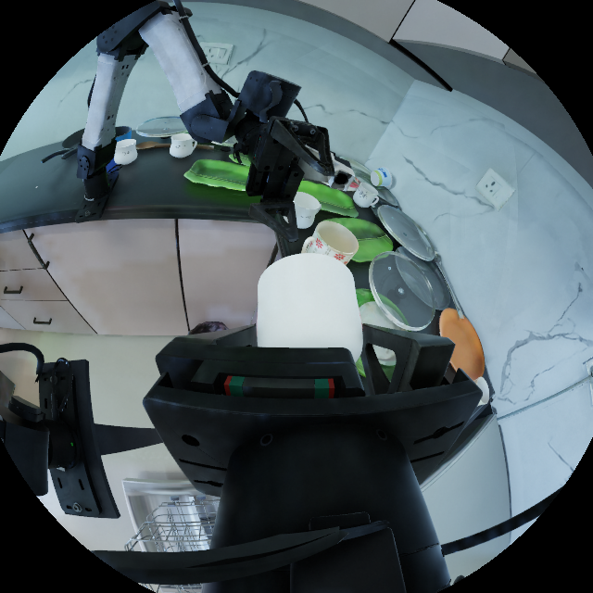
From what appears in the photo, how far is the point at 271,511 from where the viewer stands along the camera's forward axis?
2.8 centimetres

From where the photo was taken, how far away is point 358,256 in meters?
0.51

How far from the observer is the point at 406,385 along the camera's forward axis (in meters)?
0.08

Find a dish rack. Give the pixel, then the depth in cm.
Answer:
(170,504), 42.3 cm

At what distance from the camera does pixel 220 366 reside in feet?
0.20

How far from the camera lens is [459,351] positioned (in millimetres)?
476

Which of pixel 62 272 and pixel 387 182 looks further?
pixel 387 182

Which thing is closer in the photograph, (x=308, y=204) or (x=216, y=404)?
(x=216, y=404)

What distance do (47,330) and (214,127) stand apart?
136.3 centimetres

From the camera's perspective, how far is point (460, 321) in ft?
1.76

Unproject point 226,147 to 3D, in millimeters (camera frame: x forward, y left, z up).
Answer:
(622, 235, 500)

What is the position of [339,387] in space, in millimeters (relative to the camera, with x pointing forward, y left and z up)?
(59, -12, -26)

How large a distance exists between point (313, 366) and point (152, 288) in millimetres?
784

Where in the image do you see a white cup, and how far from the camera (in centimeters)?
(181, 149), 50.2 centimeters

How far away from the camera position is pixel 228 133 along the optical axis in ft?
0.84

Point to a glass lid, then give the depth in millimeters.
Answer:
[399,286], 465 millimeters

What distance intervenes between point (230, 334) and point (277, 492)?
0.241ft

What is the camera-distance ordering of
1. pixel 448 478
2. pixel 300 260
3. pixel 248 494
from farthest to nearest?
pixel 448 478
pixel 300 260
pixel 248 494

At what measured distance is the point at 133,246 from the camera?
498mm

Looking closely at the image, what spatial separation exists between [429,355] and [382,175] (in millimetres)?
933
